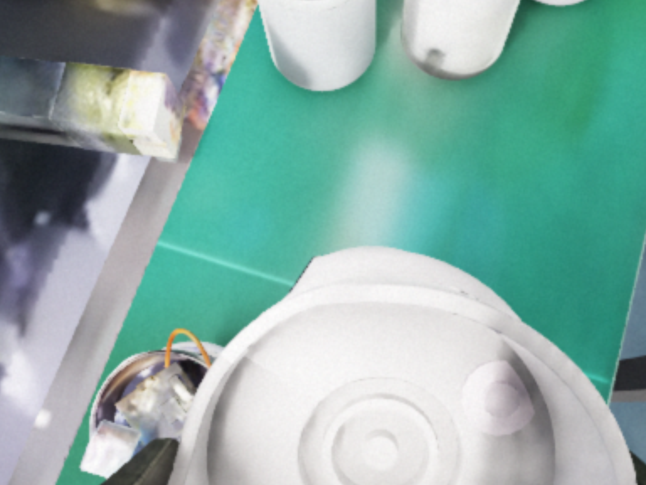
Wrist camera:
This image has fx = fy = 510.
sideways offset of the white housing at (475,32) from fingertips	right: 3 in
the white housing at (475,32) depth along approach from the fingertips	15 in
